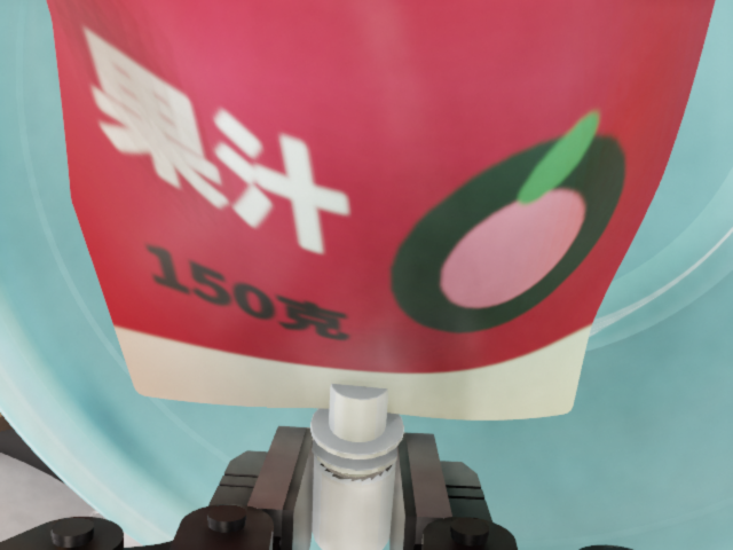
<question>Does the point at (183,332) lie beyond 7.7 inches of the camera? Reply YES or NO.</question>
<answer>NO</answer>
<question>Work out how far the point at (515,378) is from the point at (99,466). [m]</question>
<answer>0.109 meters</answer>
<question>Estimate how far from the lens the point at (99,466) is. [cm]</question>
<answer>20.1 centimeters</answer>
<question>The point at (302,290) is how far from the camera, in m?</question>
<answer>0.123 meters</answer>
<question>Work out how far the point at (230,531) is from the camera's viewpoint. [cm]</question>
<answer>10.9 centimeters</answer>
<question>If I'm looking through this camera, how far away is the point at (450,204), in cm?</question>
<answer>10.8 centimeters</answer>
